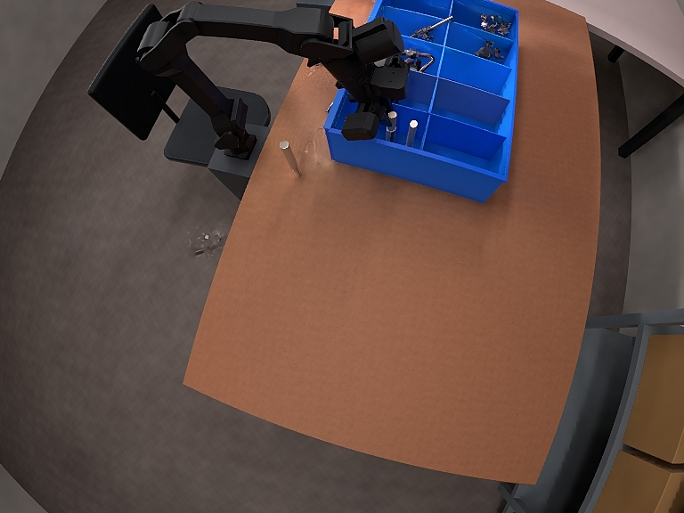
Between the point at (145, 109) and the point at (494, 80), the one closer to the camera is the point at (494, 80).
Seen from the camera, the point at (578, 240) lies at a depth of 686 millimetres.
The point at (306, 79) has a depth from the camera of 817 millimetres.
